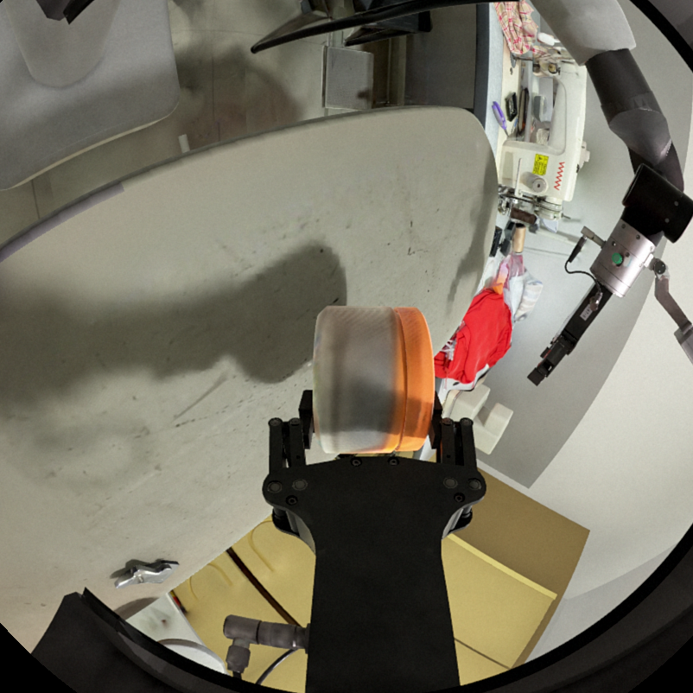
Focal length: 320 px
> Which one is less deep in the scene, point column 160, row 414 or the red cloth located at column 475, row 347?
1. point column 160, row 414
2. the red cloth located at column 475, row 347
1.
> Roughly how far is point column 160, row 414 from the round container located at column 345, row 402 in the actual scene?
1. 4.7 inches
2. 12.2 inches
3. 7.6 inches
1.
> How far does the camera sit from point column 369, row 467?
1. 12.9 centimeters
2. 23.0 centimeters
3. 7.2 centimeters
1.
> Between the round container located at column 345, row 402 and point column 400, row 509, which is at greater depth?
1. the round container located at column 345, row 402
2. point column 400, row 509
1.
